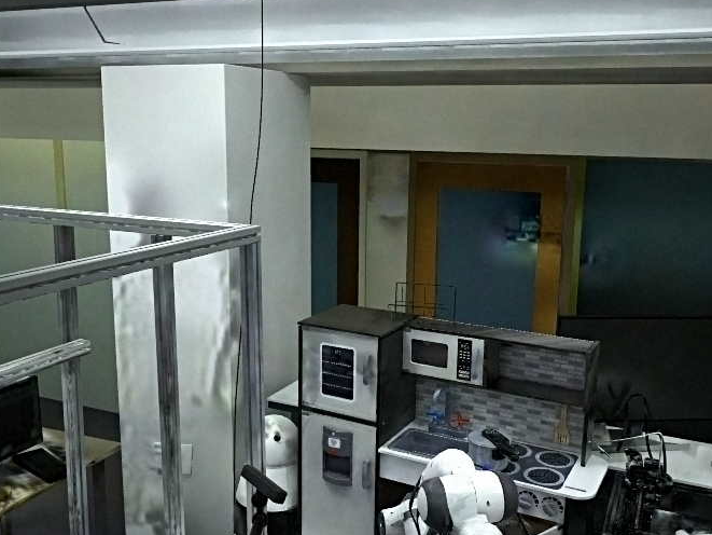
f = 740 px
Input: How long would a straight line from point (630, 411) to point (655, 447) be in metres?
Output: 0.14 m.
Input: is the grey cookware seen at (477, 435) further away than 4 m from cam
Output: No.
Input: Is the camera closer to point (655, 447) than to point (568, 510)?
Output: No.
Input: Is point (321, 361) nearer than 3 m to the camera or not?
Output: Yes.
